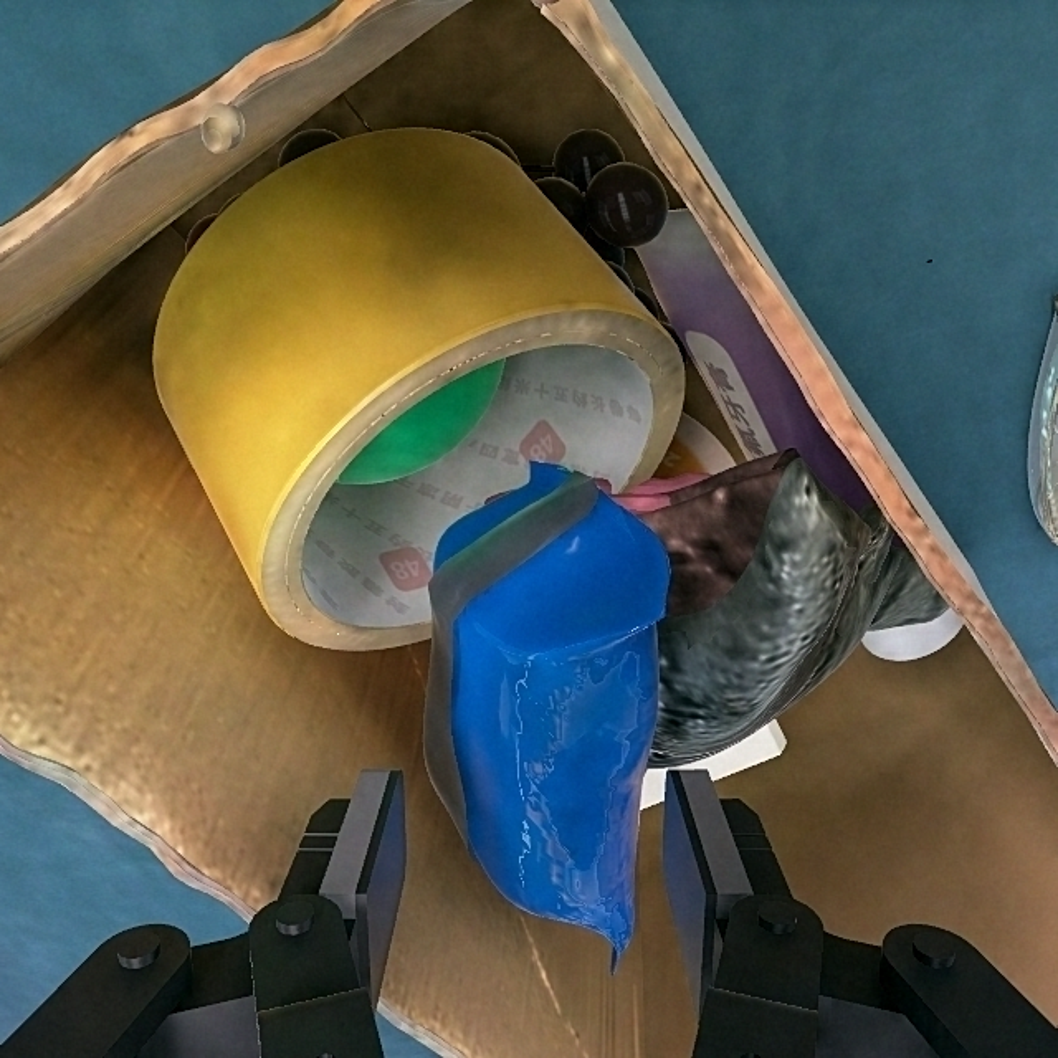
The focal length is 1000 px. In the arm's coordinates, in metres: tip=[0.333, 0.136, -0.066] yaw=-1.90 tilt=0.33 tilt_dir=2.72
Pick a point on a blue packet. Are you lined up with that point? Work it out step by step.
Blue packet: at (579, 582)
Where the gripper would land: (536, 776)
Error right in the image ≈ 0.007 m
Error up in the image ≈ 0.038 m
Image right, in the arm's axes = (cos(yaw), sin(yaw)) = (cos(-1.90), sin(-1.90)) = (-0.323, -0.946)
Image up, in the arm's axes = (-sin(yaw), cos(yaw)) = (0.946, -0.323)
Move = error right · image right + error up · image up = 0.007 · (-0.323, -0.946) + 0.038 · (0.946, -0.323) = (0.034, -0.019) m
Goal = tip + move = (0.333, 0.136) + (0.034, -0.019) = (0.367, 0.117) m
Length of the move = √(0.034² + (-0.019)²) = 0.039 m
Lined up (within 0.02 m)? 0.039 ≥ 0.02, so no
